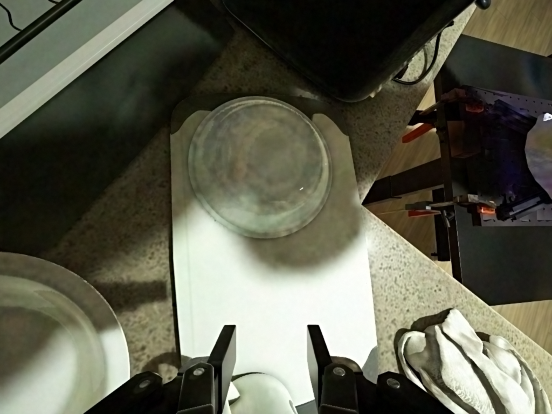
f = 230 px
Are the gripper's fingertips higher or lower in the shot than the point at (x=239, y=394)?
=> In the shot, the gripper's fingertips appear higher than the point at (x=239, y=394).
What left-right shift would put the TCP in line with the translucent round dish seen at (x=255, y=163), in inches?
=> I'd say 0.7 inches left.
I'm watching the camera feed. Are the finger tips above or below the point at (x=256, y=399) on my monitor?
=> The finger tips appear above the point at (x=256, y=399) in the picture.
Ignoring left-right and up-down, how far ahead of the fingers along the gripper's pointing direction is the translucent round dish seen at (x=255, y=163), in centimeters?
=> About 10.0 centimeters, forward only.
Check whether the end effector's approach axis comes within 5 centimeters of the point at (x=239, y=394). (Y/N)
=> N
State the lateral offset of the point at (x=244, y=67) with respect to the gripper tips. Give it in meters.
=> About 0.040 meters left.
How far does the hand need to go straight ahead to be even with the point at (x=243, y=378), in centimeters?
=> Around 11.0 centimeters forward.
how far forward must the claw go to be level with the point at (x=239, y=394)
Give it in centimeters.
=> 8.4 centimeters in the pointing direction.
